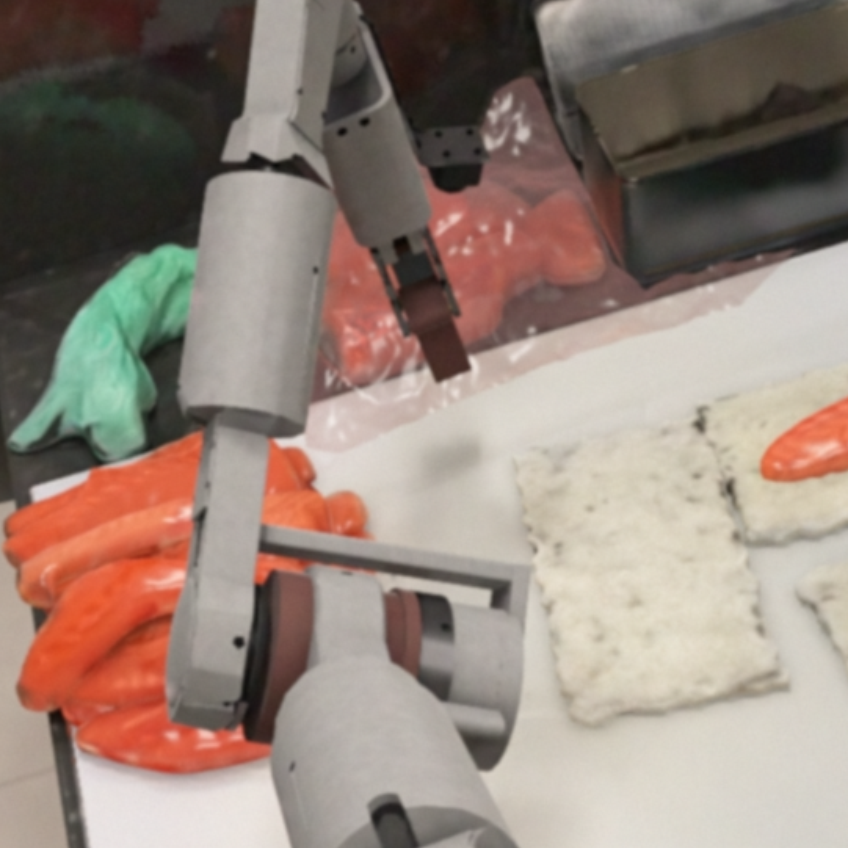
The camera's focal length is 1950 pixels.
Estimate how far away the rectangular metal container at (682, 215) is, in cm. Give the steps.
Physical size ≈ 13.3 cm
Edge pixels: (763, 26), (822, 233)
Size in pixels = √((822 − 763)² + (233 − 26)²) = 215 px
Depth = focal length × physical size ÷ size in pixels = 1950 × 13.3 ÷ 215 = 120.6 cm
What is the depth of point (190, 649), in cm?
73.7
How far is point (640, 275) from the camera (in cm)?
118.1
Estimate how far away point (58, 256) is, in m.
1.335
